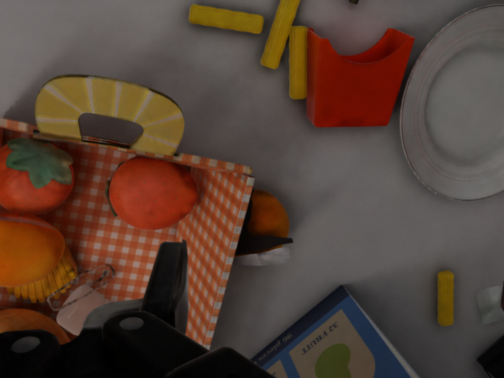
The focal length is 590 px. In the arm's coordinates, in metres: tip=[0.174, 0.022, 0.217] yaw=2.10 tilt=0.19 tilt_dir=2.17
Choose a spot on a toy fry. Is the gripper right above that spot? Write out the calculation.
Toy fry: pixel (444, 305)
Where the gripper would land: (201, 91)
Offset right in the picture ≈ 0.215 m
Offset up in the picture ≈ -0.197 m
Picture right, in the arm's axes = (cos(yaw), sin(yaw)) = (cos(2.10), sin(2.10)) = (-0.505, 0.863)
Picture up, in the arm's axes = (-sin(yaw), cos(yaw)) = (-0.863, -0.505)
Move = offset right · picture right + offset up · picture up = 0.215 · (-0.505, 0.863) + (-0.197) · (-0.863, -0.505) = (0.061, 0.285) m
New position = tip + move = (0.174, 0.022) + (0.061, 0.285) = (0.235, 0.307) m
Distance to move = √(0.061² + 0.285²) = 0.291 m
Lined up (within 0.02 m)? 0.291 ≥ 0.02, so no
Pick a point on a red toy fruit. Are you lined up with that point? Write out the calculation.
Red toy fruit: pixel (174, 195)
Where the gripper would land: (201, 91)
Offset right in the picture ≈ -0.028 m
Offset up in the picture ≈ -0.056 m
Picture right, in the arm's axes = (cos(yaw), sin(yaw)) = (cos(2.10), sin(2.10)) = (-0.505, 0.863)
Picture up, in the arm's axes = (-sin(yaw), cos(yaw)) = (-0.863, -0.505)
Move = offset right · picture right + offset up · picture up = -0.028 · (-0.505, 0.863) + (-0.056) · (-0.863, -0.505) = (0.062, 0.004) m
New position = tip + move = (0.174, 0.022) + (0.062, 0.004) = (0.236, 0.026) m
Distance to move = √(0.062² + 0.004²) = 0.062 m
Lined up (within 0.02 m)? 0.062 ≥ 0.02, so no
